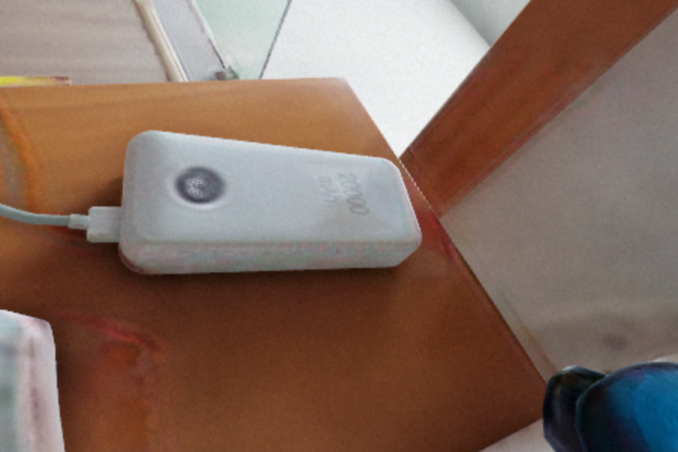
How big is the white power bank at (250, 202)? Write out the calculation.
Actual size ≈ 15.2 cm
Opposite edges: (121, 202), (409, 202)
Apparent size = 409 − 121 = 288 px
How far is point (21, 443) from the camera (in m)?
0.123
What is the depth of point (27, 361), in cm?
13.3
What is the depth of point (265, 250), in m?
0.201
